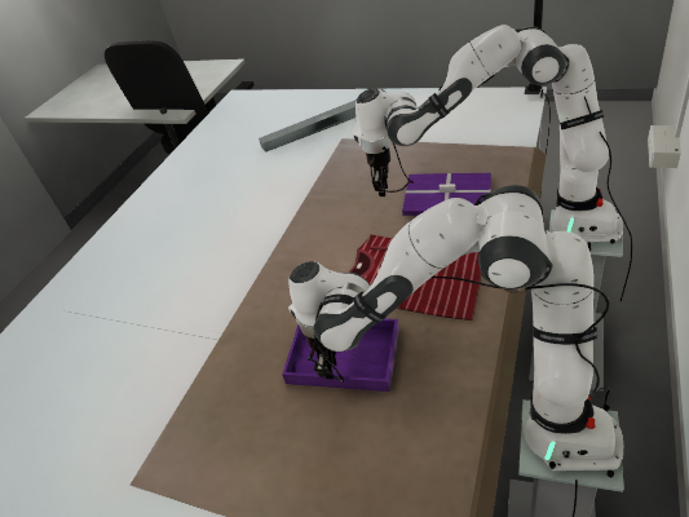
Q1. What depth does the camera see the spot at (225, 284) at? Give it in m.
A1. Its depth is about 1.89 meters.

Q2. Which is farther from the spot the photo was taken from, the spot at (241, 126) or the spot at (613, 237)?
A2. It's the spot at (241, 126).

Q3. Could you estimate how far the spot at (237, 318) is from the camera? Give it in m.
A3. It's roughly 1.77 meters from the lens.

Q4. the spot at (375, 207) further than 4 meters from cam
Write 1 for yes and 0 for no.
A4. 0

Q5. What distance is the spot at (403, 179) from the camera at? Give it in m.
A5. Looks like 2.18 meters.

Q6. How far into the scene is the spot at (498, 185), counting from the camera? Give it in m.
A6. Estimated at 2.07 meters.

